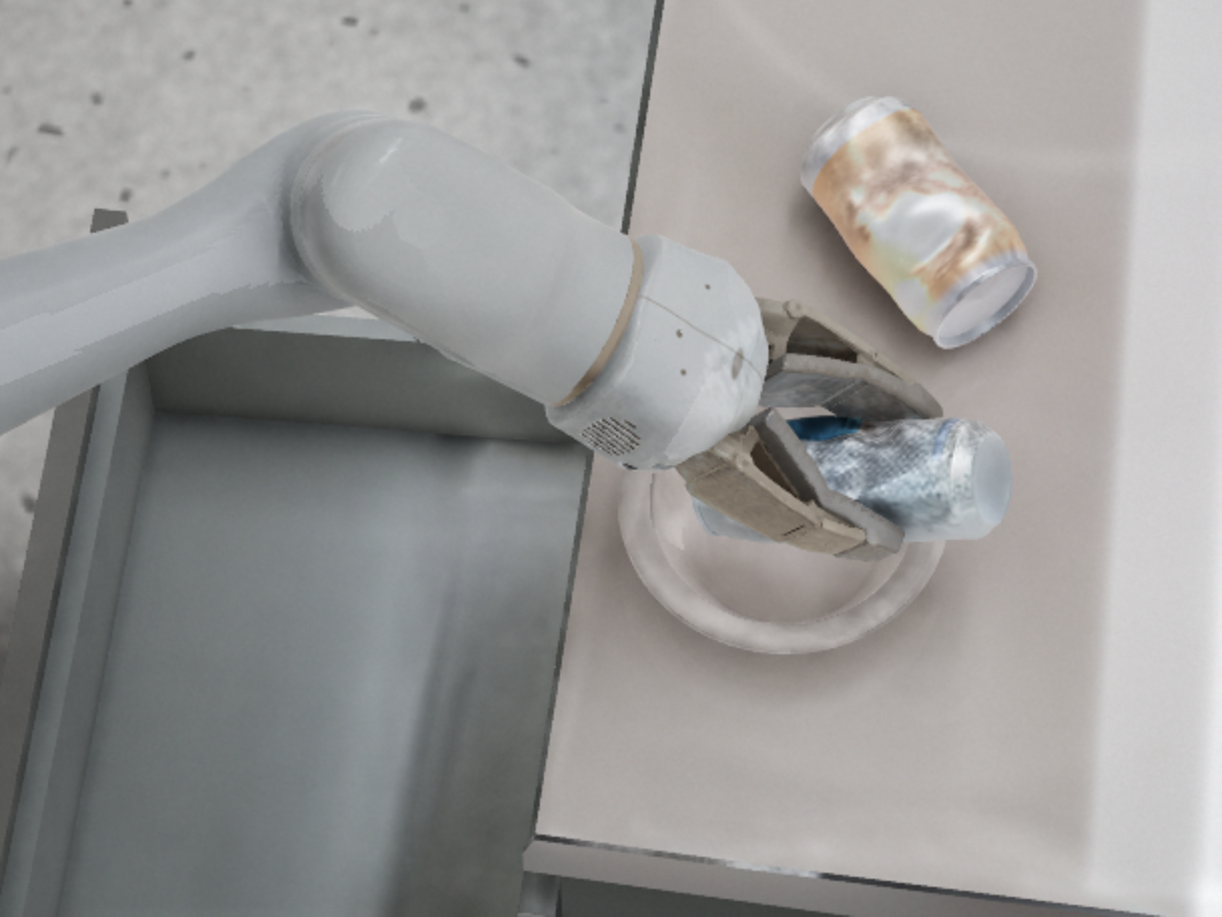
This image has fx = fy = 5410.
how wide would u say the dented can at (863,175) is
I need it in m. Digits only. 0.06
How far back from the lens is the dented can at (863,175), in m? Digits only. 2.43
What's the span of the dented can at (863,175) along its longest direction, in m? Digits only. 0.12
